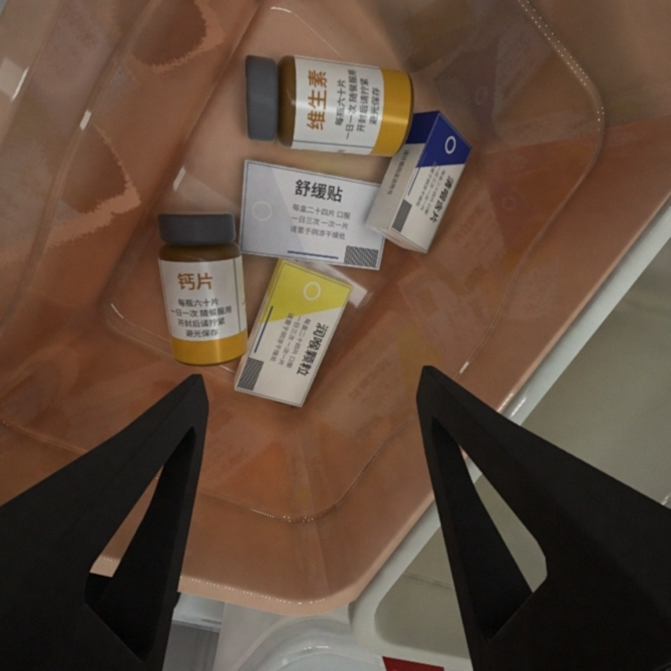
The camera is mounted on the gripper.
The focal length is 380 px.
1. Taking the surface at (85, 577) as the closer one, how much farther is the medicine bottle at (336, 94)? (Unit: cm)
Depth difference is 16.6 cm.
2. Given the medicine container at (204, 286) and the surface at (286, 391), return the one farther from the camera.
It's the surface at (286, 391).
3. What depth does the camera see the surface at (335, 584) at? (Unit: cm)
Maybe 20.6 cm.
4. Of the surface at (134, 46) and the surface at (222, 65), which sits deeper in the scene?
My answer is the surface at (222, 65).
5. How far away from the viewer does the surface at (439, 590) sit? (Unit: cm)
28.3 cm or so.
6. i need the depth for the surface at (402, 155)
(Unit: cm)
The camera is 26.2 cm from the surface at (402, 155).
